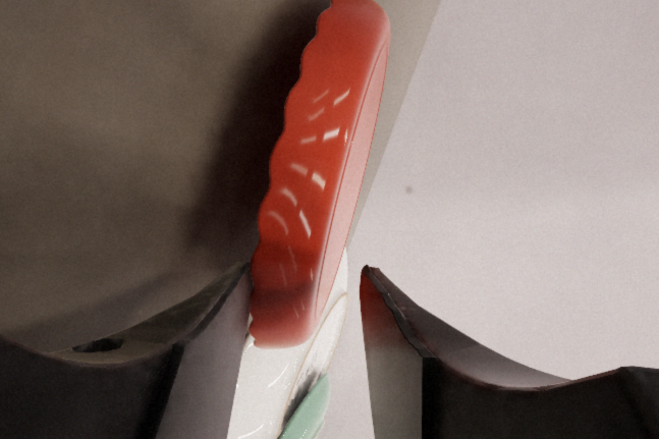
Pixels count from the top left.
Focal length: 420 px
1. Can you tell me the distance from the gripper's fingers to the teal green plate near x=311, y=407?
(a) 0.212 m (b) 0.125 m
(a) 0.212 m
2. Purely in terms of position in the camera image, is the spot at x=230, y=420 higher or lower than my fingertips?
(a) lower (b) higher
(a) lower
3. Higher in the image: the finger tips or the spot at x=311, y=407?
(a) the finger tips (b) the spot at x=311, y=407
(a) the finger tips
